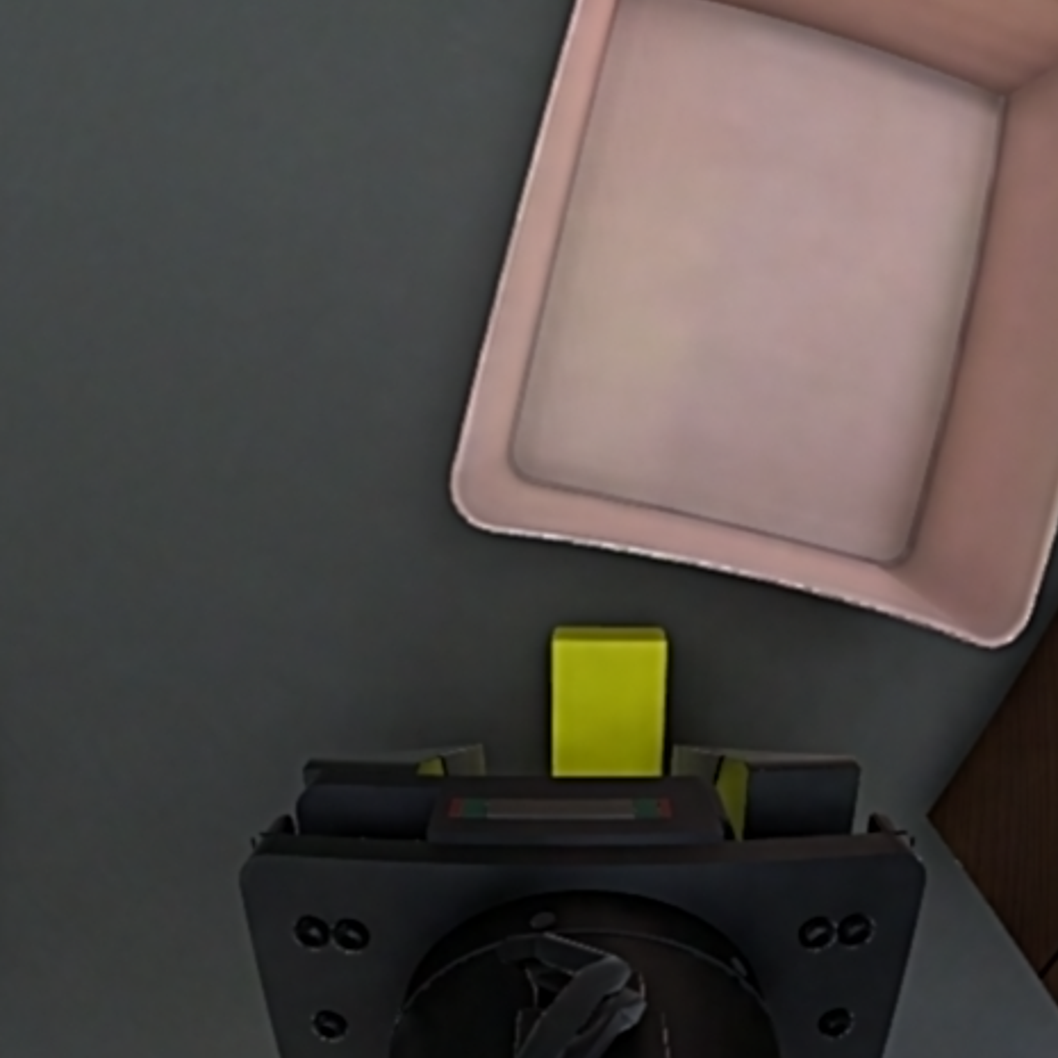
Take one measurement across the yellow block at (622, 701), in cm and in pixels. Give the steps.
True size: about 2.8 cm
Opposite edges: (552, 701), (663, 701)
Size in the image = 663 - 552 = 111 px
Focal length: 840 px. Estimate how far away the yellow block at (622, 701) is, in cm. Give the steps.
Distance from the camera = focal length * true size / size in the image = 840 * 2.8 / 111 = 21.2 cm
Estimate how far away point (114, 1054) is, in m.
0.272
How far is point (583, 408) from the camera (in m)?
0.205
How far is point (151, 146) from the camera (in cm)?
19.4
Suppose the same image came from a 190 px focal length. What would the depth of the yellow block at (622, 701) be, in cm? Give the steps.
Distance from the camera = focal length * true size / size in the image = 190 * 2.8 / 111 = 4.8 cm
